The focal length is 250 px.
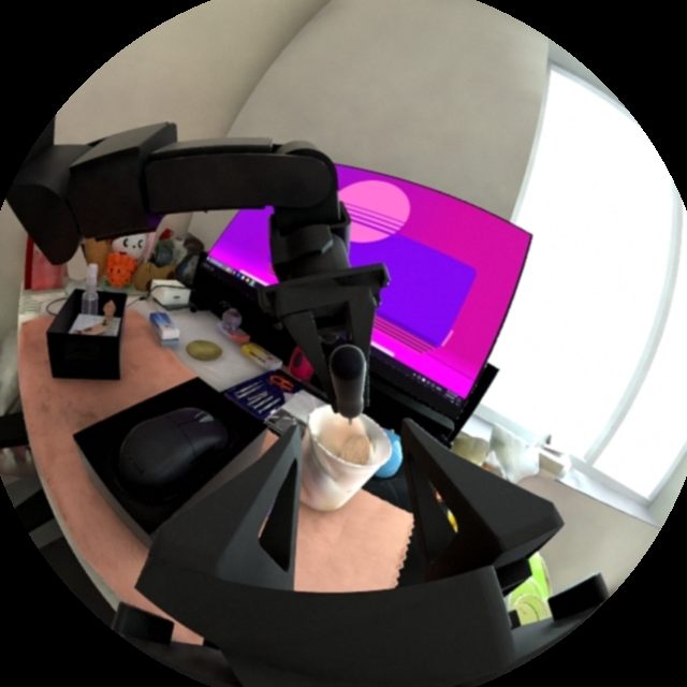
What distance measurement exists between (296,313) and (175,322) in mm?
470

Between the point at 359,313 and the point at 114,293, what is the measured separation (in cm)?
46.3

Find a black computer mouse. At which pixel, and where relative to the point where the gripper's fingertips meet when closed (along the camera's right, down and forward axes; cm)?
[171,438], offset (-14.8, 4.0, 6.0)

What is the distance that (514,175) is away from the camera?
38.0 cm

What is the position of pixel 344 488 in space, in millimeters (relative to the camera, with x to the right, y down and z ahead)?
(1, 144, 224)

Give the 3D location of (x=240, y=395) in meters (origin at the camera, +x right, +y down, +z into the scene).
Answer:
(-0.159, 0.081, 0.367)

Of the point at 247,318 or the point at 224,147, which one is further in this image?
the point at 247,318

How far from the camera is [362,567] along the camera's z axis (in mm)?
188

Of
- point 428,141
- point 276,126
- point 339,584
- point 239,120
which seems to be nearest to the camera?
point 339,584

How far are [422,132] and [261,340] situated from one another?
0.625m

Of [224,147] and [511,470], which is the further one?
[511,470]

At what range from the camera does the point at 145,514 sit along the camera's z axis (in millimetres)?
115

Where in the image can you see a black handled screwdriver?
(347, 389)

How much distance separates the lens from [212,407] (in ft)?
0.852

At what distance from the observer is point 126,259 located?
1.551 feet

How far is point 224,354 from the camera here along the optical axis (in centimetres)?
47.0

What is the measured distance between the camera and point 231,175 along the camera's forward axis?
0.483 feet

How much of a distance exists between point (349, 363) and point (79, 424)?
1.049 feet

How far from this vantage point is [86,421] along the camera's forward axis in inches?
6.96
